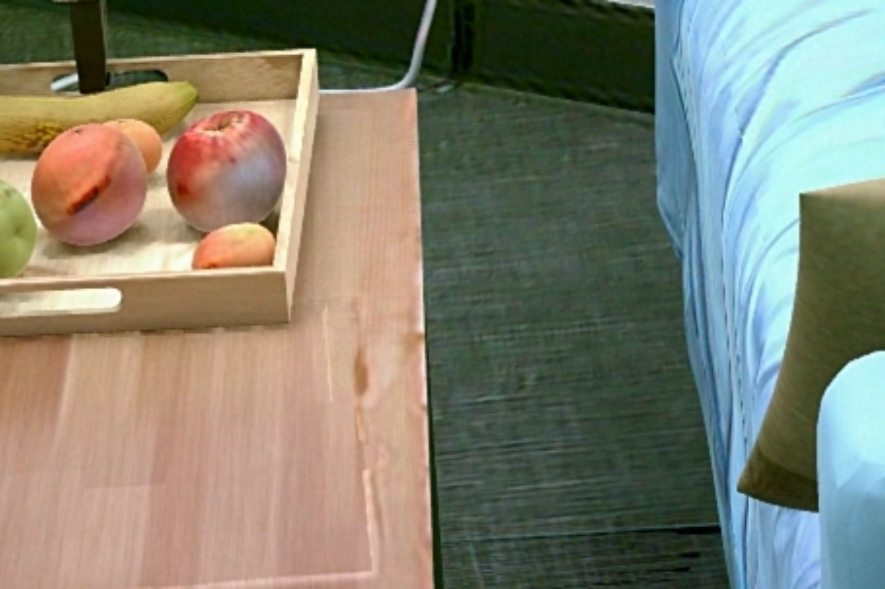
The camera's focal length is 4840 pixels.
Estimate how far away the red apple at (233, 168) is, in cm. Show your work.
Physical size: about 7.9 cm
Opposite edges: (165, 181), (286, 159)
Size in the image = sqrt((286 - 165)^2 + (181 - 159)^2) = 123 px
Depth = focal length * physical size / size in the image = 4840 * 7.9 / 123 = 310.9 cm
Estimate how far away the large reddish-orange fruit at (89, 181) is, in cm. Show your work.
Physical size: about 7.8 cm
Opposite edges: (89, 124), (89, 245)
Size in the image = 245 - 124 = 121 px
Depth = focal length * physical size / size in the image = 4840 * 7.8 / 121 = 312.0 cm
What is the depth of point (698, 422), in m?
4.059
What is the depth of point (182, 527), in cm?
269.9
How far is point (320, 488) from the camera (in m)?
2.738
